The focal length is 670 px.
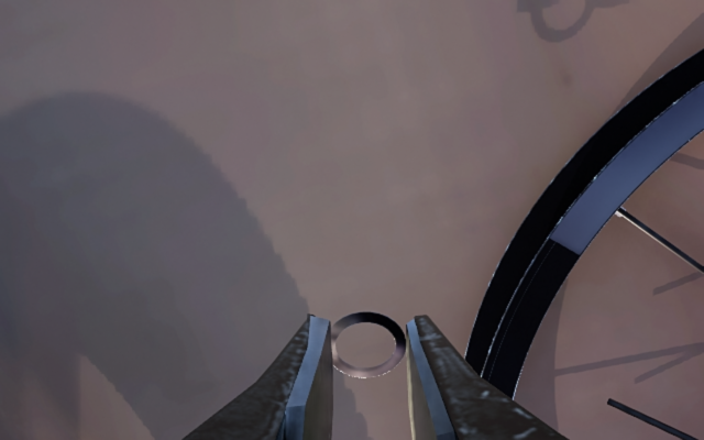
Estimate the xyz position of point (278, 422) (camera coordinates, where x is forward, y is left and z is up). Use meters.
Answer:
(0.088, 0.010, -0.027)

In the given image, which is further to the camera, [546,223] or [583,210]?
[546,223]

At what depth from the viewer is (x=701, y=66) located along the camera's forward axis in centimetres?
19.5

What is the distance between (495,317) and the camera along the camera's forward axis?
0.22 m

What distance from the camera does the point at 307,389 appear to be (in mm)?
96

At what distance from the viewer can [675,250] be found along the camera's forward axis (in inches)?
7.54

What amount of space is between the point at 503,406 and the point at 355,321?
0.188 ft

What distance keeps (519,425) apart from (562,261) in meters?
0.11

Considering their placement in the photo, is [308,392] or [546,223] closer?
[308,392]

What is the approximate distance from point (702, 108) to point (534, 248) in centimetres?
6.2

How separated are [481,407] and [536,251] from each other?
0.13 meters

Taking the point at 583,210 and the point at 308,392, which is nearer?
the point at 308,392

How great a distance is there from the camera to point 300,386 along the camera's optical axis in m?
0.10

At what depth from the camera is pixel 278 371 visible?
0.11 m

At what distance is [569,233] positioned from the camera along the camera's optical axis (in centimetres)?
18.5

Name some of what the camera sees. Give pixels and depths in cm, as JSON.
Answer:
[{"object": "small steel washer", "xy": [376, 370], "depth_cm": 15.0}]

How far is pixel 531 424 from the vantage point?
0.08m

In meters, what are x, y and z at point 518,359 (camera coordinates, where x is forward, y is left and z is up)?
(0.195, -0.048, -0.040)
